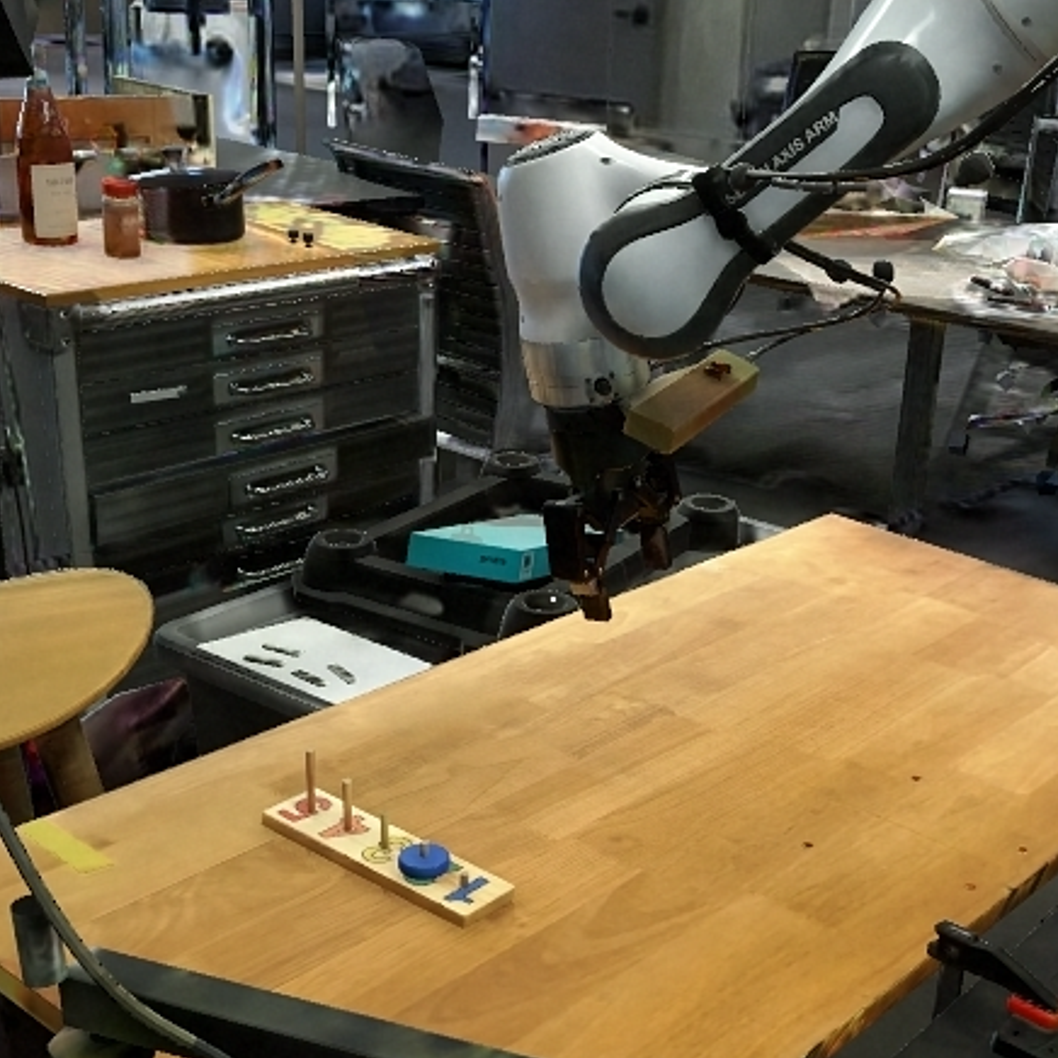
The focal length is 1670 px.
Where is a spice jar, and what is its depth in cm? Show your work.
Pixel: (112, 190)
Edges: (121, 177), (121, 259)
Apparent size = 259 - 177 = 82 px
Actual size ~ 11.5 cm
Depth = focal length * actual size / apparent size = 1670 * 11.5 / 82 = 234.2 cm
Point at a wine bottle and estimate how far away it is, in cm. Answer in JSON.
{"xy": [54, 212], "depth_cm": 245.1}
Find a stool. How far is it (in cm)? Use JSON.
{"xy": [6, 690], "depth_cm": 141.7}
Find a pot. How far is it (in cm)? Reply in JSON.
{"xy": [192, 212], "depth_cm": 251.2}
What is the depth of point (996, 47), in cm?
100.7
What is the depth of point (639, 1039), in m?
1.09
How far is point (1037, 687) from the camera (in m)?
1.64
